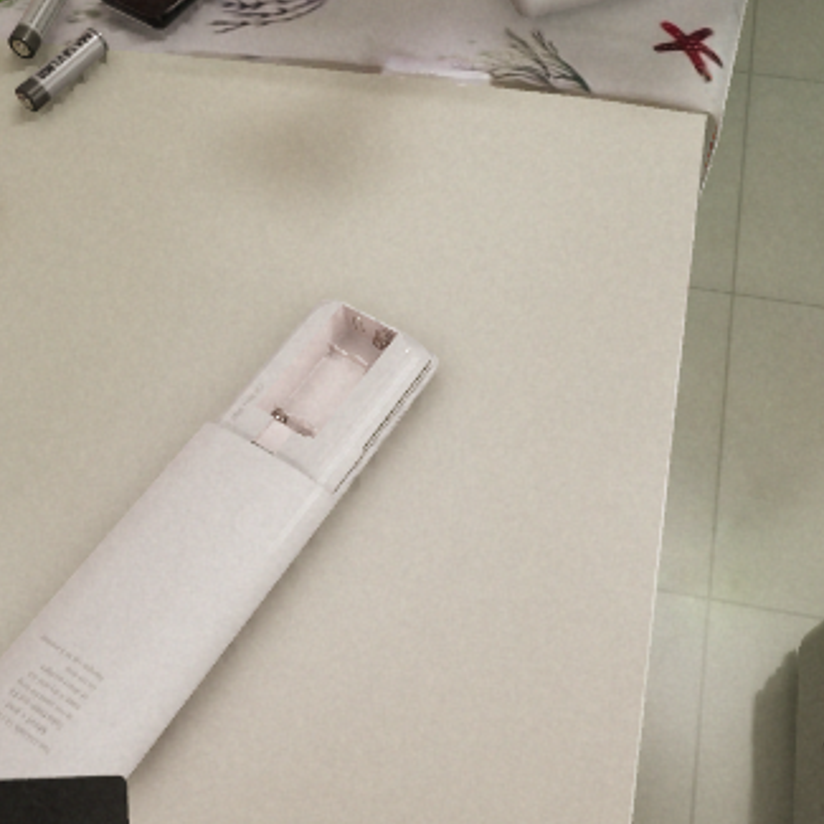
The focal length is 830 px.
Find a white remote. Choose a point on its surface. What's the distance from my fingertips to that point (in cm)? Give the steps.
Where the fingertips would meet: pixel (489, 816), depth: about 10.4 cm
White remote: pixel (219, 543), depth: about 23.4 cm
Forward = object depth - fingertip depth = 23.4 - 10.4 = 13.0 cm
Right of the fingertips: about -7.5 cm
Down from the fingertips: about -3.0 cm
Distance = sqrt(forward^2 + right^2 + down^2) = sqrt(13.0^2 + (-7.5)^2 + (-3.0)^2) = 15.3 cm
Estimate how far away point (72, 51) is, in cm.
33.5
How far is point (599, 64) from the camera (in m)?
0.348
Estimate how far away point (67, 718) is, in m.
0.213
